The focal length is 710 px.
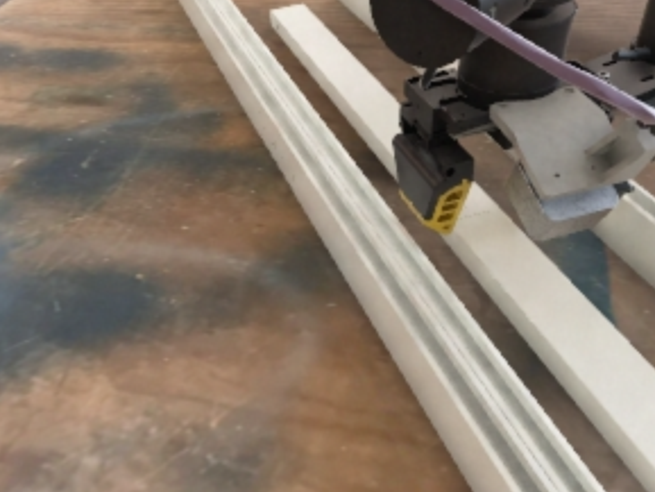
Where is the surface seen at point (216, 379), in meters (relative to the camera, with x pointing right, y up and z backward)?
(-0.067, -0.081, -0.421)

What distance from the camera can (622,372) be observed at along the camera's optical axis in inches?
15.68

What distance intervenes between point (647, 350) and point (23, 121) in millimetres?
579

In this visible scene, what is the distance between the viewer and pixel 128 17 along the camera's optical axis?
887 millimetres

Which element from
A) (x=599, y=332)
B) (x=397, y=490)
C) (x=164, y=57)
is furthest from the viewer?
(x=164, y=57)

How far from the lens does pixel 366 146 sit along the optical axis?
62.3cm

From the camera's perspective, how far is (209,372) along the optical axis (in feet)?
1.395

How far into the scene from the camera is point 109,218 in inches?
21.78

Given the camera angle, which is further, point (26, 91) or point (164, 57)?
point (164, 57)

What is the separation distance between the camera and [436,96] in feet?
1.432

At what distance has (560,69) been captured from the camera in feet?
0.967

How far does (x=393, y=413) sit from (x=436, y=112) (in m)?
0.172

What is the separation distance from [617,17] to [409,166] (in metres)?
0.472

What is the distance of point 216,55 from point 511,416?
1.759 ft

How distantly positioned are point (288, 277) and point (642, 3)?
22.38 inches

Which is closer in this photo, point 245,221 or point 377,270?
point 377,270

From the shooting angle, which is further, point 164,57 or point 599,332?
point 164,57

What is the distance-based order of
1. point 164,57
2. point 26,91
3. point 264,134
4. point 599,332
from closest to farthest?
1. point 599,332
2. point 264,134
3. point 26,91
4. point 164,57

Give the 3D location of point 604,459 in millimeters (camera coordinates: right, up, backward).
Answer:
(140, -109, -376)

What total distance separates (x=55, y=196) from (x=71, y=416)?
0.799 feet

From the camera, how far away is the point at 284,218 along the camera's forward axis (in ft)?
1.789

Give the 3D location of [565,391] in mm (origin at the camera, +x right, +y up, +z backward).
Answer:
(132, -82, -411)

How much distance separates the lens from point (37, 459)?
0.377 meters
